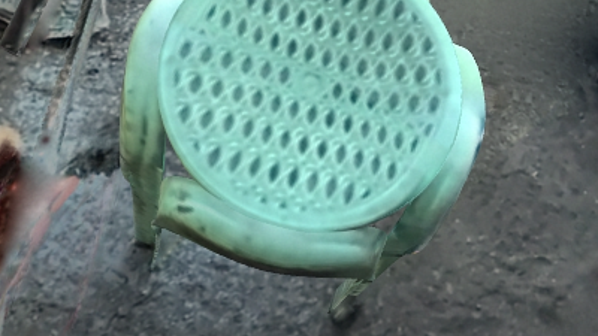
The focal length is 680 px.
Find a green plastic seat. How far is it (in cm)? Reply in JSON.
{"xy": [286, 72], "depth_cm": 60.7}
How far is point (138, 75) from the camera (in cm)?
57.6
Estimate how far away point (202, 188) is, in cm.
55.9
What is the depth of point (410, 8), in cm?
63.7
